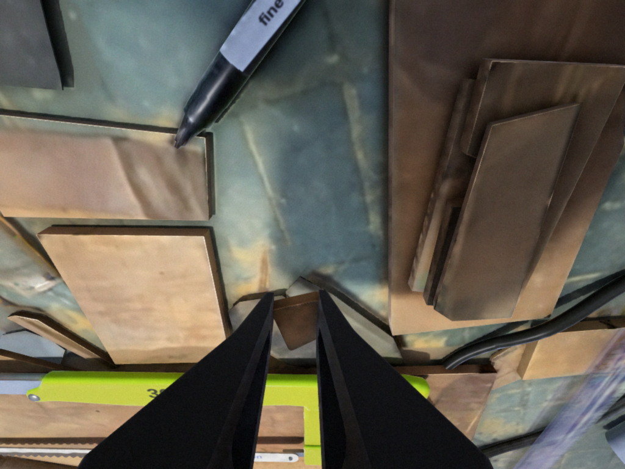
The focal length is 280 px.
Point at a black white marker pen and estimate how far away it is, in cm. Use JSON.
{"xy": [242, 62], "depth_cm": 9.4}
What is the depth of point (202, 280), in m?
0.146
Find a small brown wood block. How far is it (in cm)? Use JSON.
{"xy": [133, 173], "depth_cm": 12.0}
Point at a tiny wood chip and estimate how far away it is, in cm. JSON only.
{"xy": [301, 315], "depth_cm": 11.2}
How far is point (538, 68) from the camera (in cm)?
8.8
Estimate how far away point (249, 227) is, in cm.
14.0
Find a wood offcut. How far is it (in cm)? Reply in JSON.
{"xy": [522, 190], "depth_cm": 10.2}
